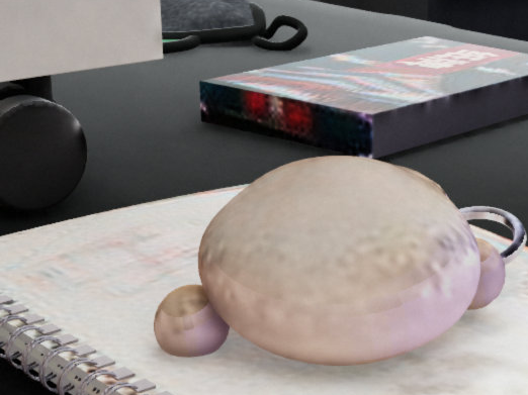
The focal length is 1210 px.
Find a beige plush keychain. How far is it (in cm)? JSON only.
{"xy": [359, 224], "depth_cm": 27.4}
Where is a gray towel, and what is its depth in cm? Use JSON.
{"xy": [193, 9], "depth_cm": 70.9}
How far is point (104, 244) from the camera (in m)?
0.360
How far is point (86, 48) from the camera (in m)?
0.395
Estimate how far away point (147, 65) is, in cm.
65.0
